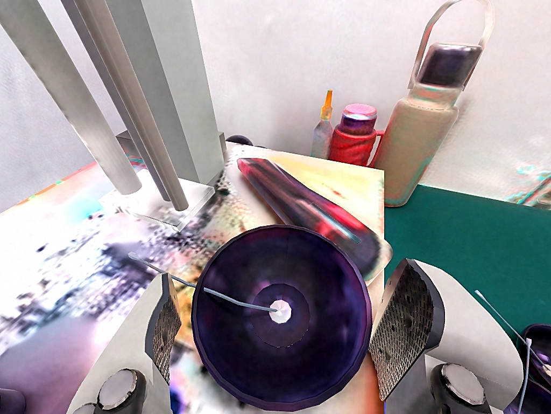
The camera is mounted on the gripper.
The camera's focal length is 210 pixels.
Is it the beige thermos at pixel column 410, row 152 or the dark hollow half ball at pixel column 287, row 276 that's farther from the camera? Answer in a sentence. The beige thermos lies farther out.
Work out how far the surface at column 28, row 386 is from the camera's viewpoint. Use centimetres. Tell me briefly. Around 9.7cm.
How far away from the viewer does the surface at column 402, row 206 sit? Use centimetres. Tell me briefly. Somewhere near 41.1cm.
depth of the surface at column 546, row 140
Use centimetres. Tell me briefly. Looks like 35.8cm.
